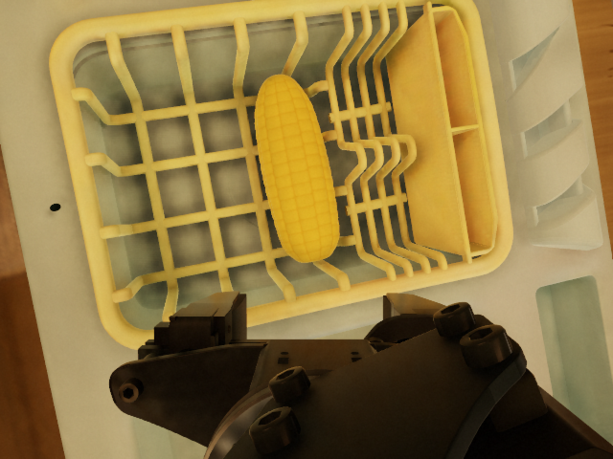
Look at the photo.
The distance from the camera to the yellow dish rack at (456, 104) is 23.9 centimetres.
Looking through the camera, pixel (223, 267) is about 25.8 centimetres away.
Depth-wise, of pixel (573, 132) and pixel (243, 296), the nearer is pixel (243, 296).
